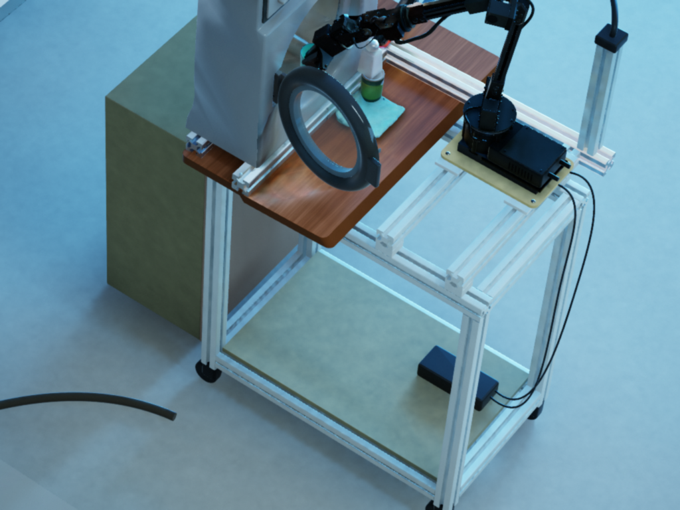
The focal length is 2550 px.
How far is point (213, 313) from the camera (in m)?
5.20
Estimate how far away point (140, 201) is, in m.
5.28
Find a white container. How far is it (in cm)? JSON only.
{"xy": [375, 61], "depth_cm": 486.9}
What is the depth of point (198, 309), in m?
5.40
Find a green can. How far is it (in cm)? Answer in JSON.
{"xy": [372, 87], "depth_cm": 490.2}
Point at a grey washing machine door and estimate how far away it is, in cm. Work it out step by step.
Location: (324, 103)
Endpoints: (297, 67), (358, 190)
Size in pixels = √((358 - 297)² + (190 - 67)²) = 137 px
Actual size ≈ 24.8 cm
Distance = focal length · actual size / size in pixels = 2550 · 24.8 / 137 = 461.6 cm
